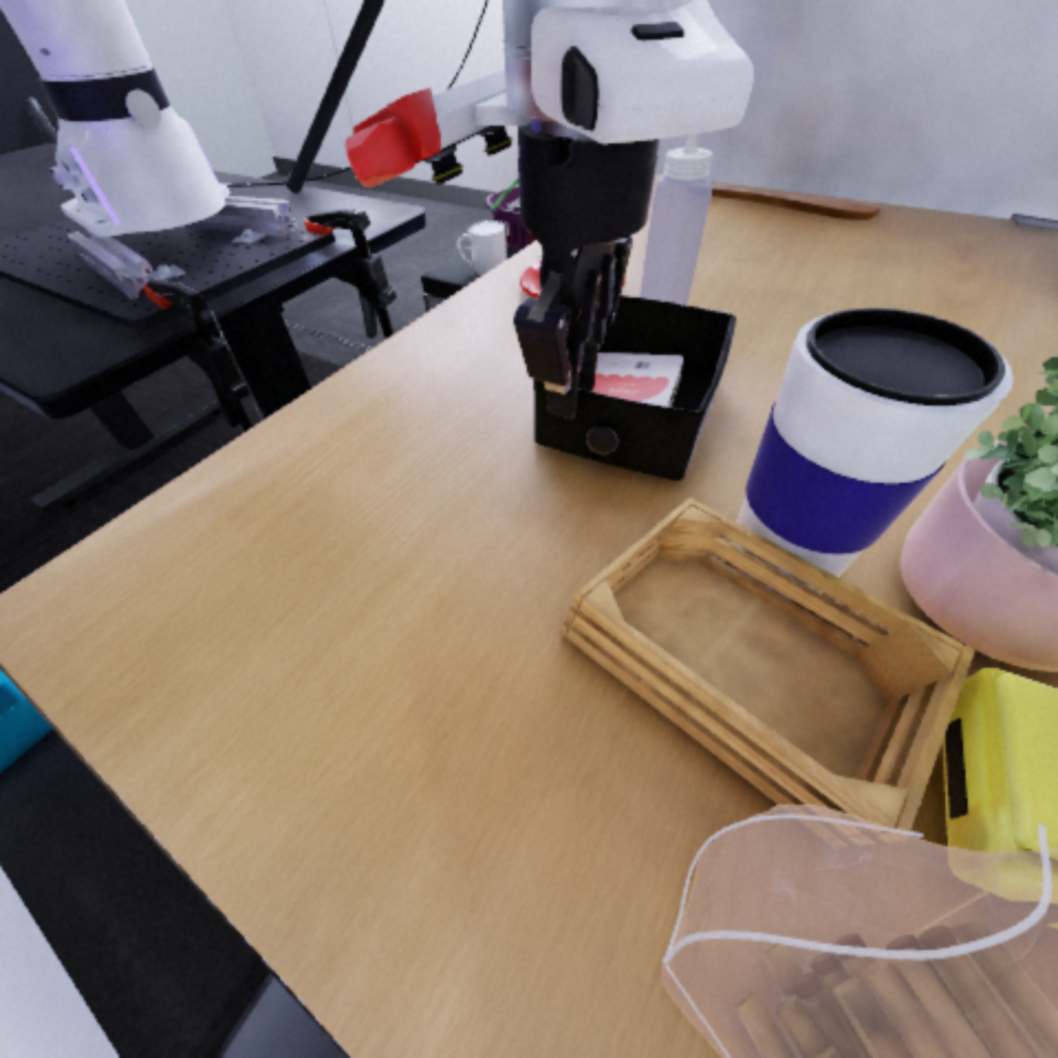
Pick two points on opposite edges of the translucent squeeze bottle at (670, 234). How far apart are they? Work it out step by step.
Actual size ≈ 4.9 cm
Edge pixels: (648, 231), (700, 240)
Size in pixels = √((700 - 648)² + (240 - 231)²) = 53 px
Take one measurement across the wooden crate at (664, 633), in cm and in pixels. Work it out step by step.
Actual size ≈ 12.1 cm
Edge pixels: (718, 757), (820, 569)
Size in pixels = √((820 - 718)² + (757 - 569)²) = 214 px
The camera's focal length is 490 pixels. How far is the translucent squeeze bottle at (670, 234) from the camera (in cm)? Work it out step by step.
Depth = focal length × actual size / size in pixels = 490 × 4.9 / 53 = 45.3 cm
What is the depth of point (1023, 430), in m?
0.25
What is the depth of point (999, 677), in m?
0.23
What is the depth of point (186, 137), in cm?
61.0
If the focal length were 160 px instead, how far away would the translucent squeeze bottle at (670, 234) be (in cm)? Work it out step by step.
Depth = focal length × actual size / size in pixels = 160 × 4.9 / 53 = 14.8 cm
